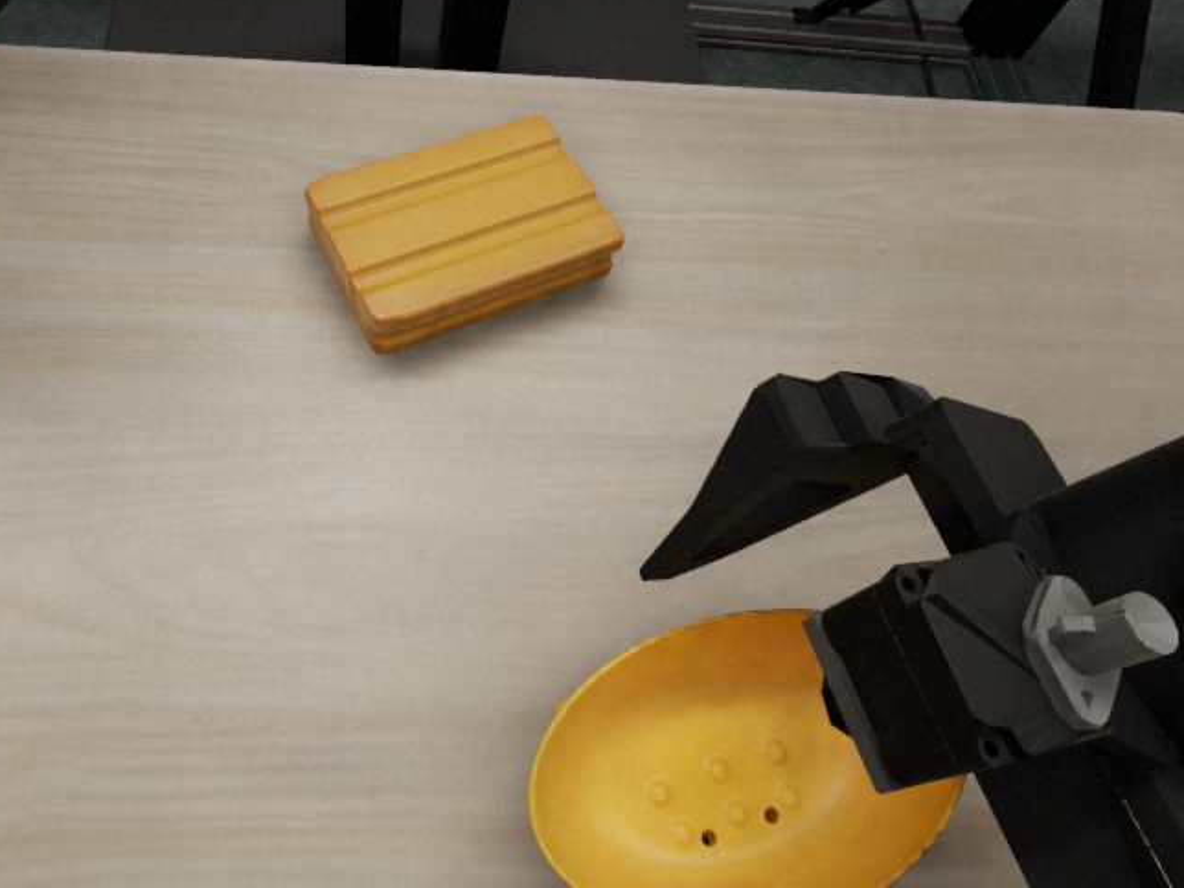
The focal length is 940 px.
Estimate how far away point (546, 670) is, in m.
0.306
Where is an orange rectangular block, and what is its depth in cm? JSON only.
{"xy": [471, 204], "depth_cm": 36.2}
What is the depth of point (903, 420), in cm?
19.9
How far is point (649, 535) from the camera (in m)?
0.334
